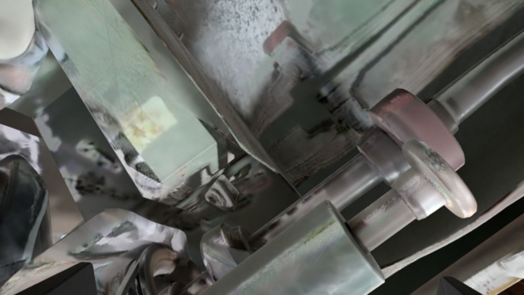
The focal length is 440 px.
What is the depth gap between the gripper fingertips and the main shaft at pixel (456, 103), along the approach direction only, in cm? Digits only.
28.1
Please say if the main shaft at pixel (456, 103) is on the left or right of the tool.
right
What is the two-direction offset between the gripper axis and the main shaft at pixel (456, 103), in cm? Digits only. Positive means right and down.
15.8, 3.8
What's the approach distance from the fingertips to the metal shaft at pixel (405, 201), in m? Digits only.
0.104
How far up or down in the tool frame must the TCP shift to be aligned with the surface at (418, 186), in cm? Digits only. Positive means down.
2.6
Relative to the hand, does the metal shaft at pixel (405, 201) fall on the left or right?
right
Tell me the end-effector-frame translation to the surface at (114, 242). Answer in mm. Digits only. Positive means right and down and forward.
-145, 162, 240
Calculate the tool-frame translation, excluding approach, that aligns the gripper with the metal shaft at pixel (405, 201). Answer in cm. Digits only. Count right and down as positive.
6.8, 3.3
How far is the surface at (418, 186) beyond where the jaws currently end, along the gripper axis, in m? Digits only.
0.106
